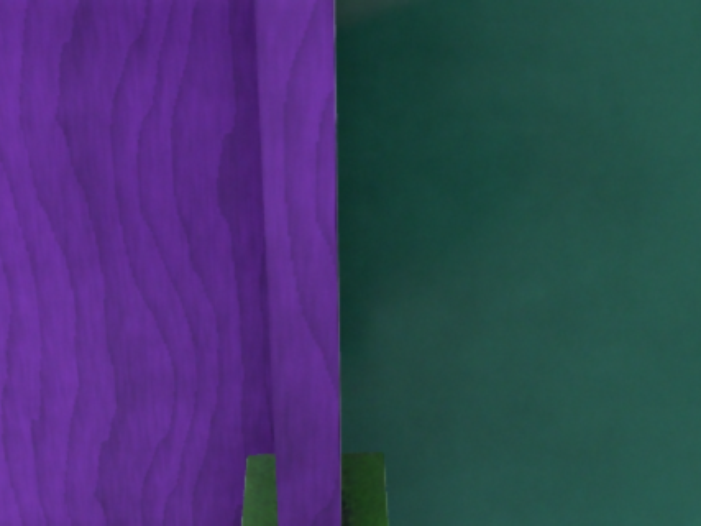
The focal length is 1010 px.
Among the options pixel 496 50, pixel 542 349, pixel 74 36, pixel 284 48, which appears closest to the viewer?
pixel 284 48

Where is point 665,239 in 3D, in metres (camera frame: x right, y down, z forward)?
(0.056, -0.004, 0.179)

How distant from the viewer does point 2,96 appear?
0.465ft

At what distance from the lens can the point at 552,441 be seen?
0.647 ft

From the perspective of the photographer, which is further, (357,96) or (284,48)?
(357,96)

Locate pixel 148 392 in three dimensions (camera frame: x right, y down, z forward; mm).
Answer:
(-32, 20, 161)

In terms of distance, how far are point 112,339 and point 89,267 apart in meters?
0.012

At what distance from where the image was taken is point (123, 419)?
0.536 feet

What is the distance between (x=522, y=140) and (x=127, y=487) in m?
0.088

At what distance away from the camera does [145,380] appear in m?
0.160

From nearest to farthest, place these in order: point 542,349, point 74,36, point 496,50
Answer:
point 74,36
point 496,50
point 542,349

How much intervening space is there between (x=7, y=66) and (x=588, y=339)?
111 mm

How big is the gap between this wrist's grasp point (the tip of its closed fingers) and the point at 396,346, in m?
0.037

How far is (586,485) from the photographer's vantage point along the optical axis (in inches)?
7.96

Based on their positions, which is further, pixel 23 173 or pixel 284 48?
pixel 23 173

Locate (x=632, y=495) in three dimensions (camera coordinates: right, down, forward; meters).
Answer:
(0.057, 0.047, 0.204)

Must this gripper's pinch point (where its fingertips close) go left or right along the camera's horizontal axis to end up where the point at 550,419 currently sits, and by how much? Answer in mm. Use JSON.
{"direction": "right", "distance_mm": 44}

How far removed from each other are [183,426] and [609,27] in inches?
3.71

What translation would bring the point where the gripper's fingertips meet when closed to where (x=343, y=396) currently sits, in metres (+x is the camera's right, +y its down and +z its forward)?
(0.005, -0.015, 0.028)

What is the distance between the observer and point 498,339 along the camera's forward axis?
0.613 feet

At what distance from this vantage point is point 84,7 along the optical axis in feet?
0.449

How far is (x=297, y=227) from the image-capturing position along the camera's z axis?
0.113 meters

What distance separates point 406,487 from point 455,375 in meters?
0.027

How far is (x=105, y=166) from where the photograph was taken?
0.146m

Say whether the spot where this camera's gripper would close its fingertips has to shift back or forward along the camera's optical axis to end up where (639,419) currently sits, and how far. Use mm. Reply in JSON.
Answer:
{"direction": "forward", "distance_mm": 33}

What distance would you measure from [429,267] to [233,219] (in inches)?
1.73

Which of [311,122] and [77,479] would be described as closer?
[311,122]
